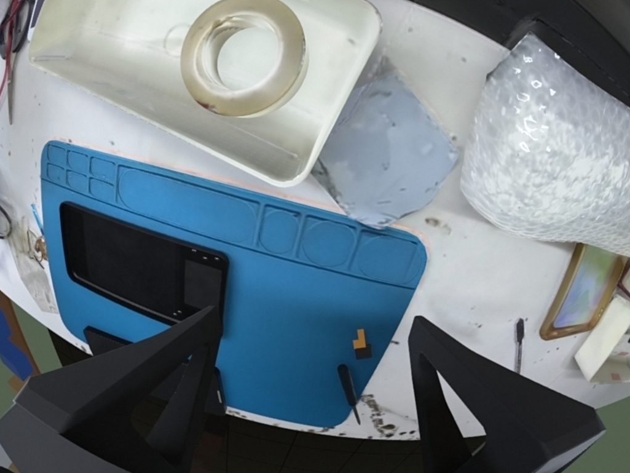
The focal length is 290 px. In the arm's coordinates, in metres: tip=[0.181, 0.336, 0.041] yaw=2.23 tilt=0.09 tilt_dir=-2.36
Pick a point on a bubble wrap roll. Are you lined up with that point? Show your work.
Bubble wrap roll: pixel (568, 179)
Where the gripper would land: (321, 254)
Offset right in the picture ≈ 0.106 m
Offset up in the picture ≈ 0.062 m
Picture right, in the arm's axes = (cos(yaw), sin(yaw)) = (cos(2.23), sin(2.23)) = (-0.612, 0.790)
Picture up, in the arm's axes = (-sin(yaw), cos(yaw)) = (-0.790, -0.612)
Move = offset right × picture right + offset up × picture up = 0.106 × (-0.612, 0.790) + 0.062 × (-0.790, -0.612) = (-0.114, 0.046) m
Target = tip + move = (0.181, 0.336) + (-0.114, 0.046) = (0.067, 0.382) m
Distance to move = √((-0.114)² + 0.046²) = 0.123 m
Lined up (within 0.02 m)? 0.123 ≥ 0.02, so no
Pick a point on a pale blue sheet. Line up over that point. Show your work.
Pale blue sheet: pixel (380, 128)
Where the gripper would land: (321, 254)
Offset right in the picture ≈ 0.029 m
Offset up in the picture ≈ 0.073 m
Picture right, in the arm's axes = (cos(yaw), sin(yaw)) = (cos(2.23), sin(2.23)) = (-0.612, 0.790)
Picture up, in the arm's axes = (-sin(yaw), cos(yaw)) = (-0.790, -0.612)
Move = offset right × picture right + offset up × picture up = 0.029 × (-0.612, 0.790) + 0.073 × (-0.790, -0.612) = (-0.075, -0.022) m
Target = tip + move = (0.181, 0.336) + (-0.075, -0.022) = (0.106, 0.314) m
Distance to move = √((-0.075)² + (-0.022)²) = 0.078 m
Already lined up (within 0.02 m)? 0.078 ≥ 0.02, so no
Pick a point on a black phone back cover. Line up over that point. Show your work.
Black phone back cover: pixel (165, 283)
Where the gripper would land: (321, 254)
Offset right in the picture ≈ -0.107 m
Offset up in the picture ≈ -0.029 m
Picture right, in the arm's axes = (cos(yaw), sin(yaw)) = (cos(2.23), sin(2.23)) = (-0.612, 0.790)
Picture up, in the arm's axes = (-sin(yaw), cos(yaw)) = (-0.790, -0.612)
Move = offset right × picture right + offset up × picture up = -0.107 × (-0.612, 0.790) + (-0.029) × (-0.790, -0.612) = (0.088, -0.067) m
Target = tip + move = (0.181, 0.336) + (0.088, -0.067) = (0.269, 0.269) m
Distance to move = √(0.088² + (-0.067)²) = 0.111 m
Already lined up (within 0.02 m)? 0.111 ≥ 0.02, so no
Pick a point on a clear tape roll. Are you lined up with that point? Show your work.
Clear tape roll: pixel (240, 103)
Where the gripper would land: (321, 254)
Offset right in the picture ≈ -0.039 m
Offset up in the picture ≈ 0.083 m
Picture right, in the arm's axes = (cos(yaw), sin(yaw)) = (cos(2.23), sin(2.23)) = (-0.612, 0.790)
Picture up, in the arm's axes = (-sin(yaw), cos(yaw)) = (-0.790, -0.612)
Move = offset right × picture right + offset up × picture up = -0.039 × (-0.612, 0.790) + 0.083 × (-0.790, -0.612) = (-0.042, -0.082) m
Target = tip + move = (0.181, 0.336) + (-0.042, -0.082) = (0.139, 0.254) m
Distance to move = √((-0.042)² + (-0.082)²) = 0.092 m
Lined up (within 0.02 m)? 0.092 ≥ 0.02, so no
